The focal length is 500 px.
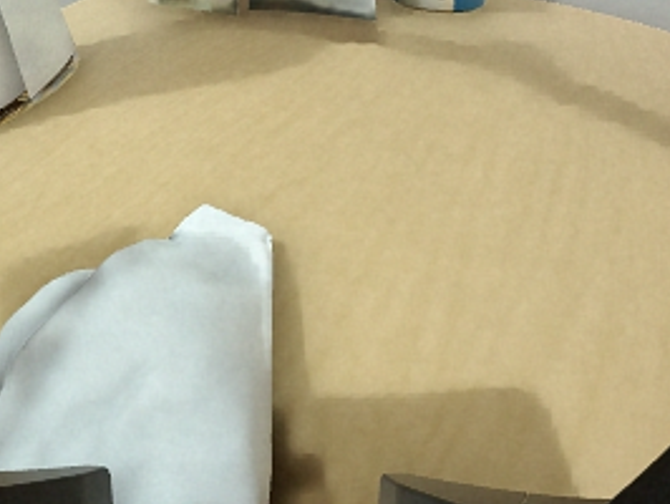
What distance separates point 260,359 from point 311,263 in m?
0.053

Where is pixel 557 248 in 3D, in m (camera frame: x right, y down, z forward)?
(0.083, -0.001, 0.172)

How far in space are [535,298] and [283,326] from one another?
83 mm

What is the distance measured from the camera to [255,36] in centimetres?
34.3

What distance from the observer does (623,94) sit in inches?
10.23

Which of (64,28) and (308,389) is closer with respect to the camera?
(308,389)

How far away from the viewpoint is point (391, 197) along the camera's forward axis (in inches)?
7.73

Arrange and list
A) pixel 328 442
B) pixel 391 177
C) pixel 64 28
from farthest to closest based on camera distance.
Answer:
pixel 64 28
pixel 391 177
pixel 328 442

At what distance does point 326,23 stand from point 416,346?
29.2 centimetres

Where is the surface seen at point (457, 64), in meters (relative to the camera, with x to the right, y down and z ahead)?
(0.078, -0.116, 0.288)

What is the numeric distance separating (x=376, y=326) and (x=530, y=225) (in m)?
0.076

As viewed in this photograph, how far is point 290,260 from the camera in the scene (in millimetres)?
174

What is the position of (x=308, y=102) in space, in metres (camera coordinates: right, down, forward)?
(-0.013, -0.081, 0.259)

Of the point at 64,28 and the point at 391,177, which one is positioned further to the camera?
the point at 64,28

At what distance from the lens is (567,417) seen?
125 mm

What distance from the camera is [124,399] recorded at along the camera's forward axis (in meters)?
0.112

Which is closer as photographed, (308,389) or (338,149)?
(308,389)

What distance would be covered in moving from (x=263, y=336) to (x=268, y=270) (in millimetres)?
29

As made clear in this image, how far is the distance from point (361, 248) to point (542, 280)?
6.5 centimetres

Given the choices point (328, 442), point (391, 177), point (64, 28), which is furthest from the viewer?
point (64, 28)

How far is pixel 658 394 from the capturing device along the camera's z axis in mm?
126

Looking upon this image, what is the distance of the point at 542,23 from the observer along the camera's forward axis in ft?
1.143

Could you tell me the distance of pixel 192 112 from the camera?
26.1 centimetres
